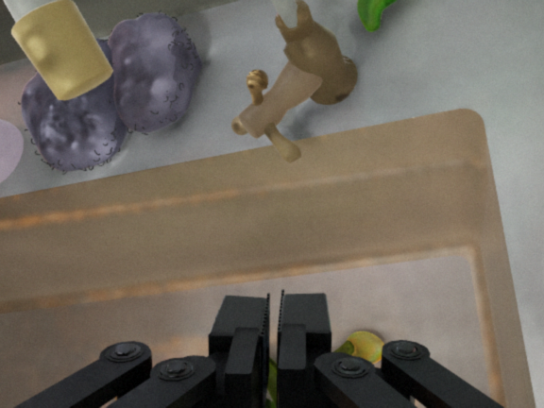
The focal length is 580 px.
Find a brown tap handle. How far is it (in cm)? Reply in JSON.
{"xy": [274, 134], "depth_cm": 28.9}
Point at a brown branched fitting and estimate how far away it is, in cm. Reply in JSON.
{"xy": [312, 42], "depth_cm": 28.3}
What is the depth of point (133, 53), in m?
0.32
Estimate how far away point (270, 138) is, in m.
0.29
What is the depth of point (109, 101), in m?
0.33
